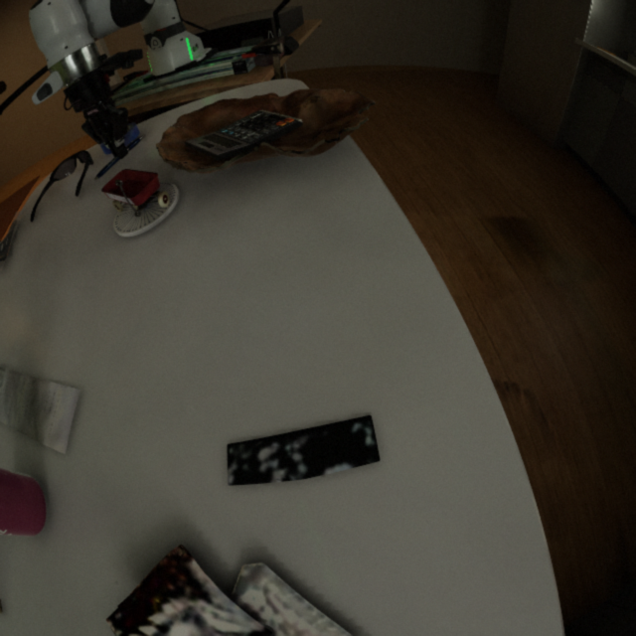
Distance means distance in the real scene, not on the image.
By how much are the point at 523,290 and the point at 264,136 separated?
1145 mm

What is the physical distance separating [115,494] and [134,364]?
0.120 metres

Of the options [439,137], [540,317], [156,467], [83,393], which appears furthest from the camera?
[439,137]

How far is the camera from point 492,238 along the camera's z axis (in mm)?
1218

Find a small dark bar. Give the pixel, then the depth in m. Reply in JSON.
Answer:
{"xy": [307, 453], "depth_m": 0.204}

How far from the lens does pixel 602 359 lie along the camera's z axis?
0.880m

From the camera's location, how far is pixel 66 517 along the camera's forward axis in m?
0.183

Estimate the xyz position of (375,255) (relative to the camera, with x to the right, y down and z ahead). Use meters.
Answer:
(0.053, -0.058, 0.286)

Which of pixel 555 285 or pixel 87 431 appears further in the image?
pixel 555 285

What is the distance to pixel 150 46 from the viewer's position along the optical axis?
55.6 centimetres

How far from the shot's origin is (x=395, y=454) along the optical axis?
0.199 m

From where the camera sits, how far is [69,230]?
15.53 inches

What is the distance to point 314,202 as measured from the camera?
334 millimetres

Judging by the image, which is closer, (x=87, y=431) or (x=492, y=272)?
(x=87, y=431)

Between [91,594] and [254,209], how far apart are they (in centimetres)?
43.1

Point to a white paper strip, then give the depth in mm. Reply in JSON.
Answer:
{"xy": [49, 413], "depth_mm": 234}

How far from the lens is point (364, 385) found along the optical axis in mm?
227

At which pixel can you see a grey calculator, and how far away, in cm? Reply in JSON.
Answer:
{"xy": [271, 125], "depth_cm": 38.0}

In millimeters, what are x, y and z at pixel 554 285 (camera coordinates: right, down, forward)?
(995, -136, 1068)

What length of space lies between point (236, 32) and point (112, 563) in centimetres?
136.9
